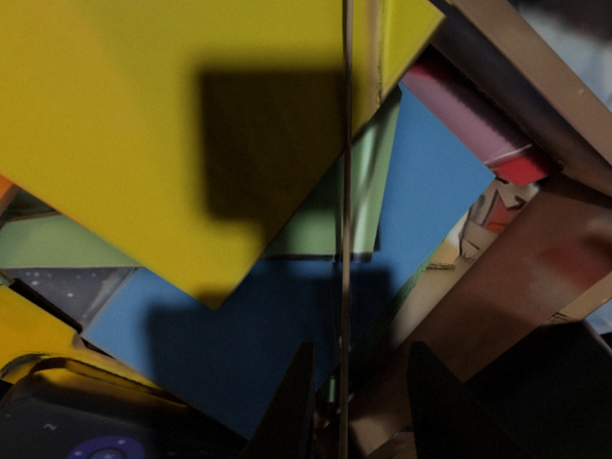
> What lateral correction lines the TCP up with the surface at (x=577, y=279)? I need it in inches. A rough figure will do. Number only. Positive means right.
3
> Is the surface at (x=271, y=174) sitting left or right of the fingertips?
left
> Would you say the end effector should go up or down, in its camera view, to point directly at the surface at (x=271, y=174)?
up
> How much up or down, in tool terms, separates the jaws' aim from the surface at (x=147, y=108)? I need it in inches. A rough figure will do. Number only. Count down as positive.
-2
